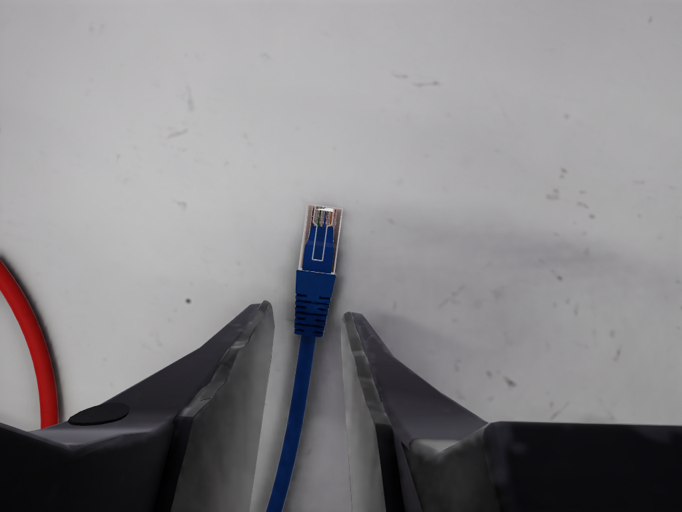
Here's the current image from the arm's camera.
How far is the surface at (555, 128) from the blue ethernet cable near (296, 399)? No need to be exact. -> 13 cm
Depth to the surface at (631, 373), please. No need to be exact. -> 18 cm
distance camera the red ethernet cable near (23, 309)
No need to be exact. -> 17 cm
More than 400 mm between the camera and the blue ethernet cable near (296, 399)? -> no
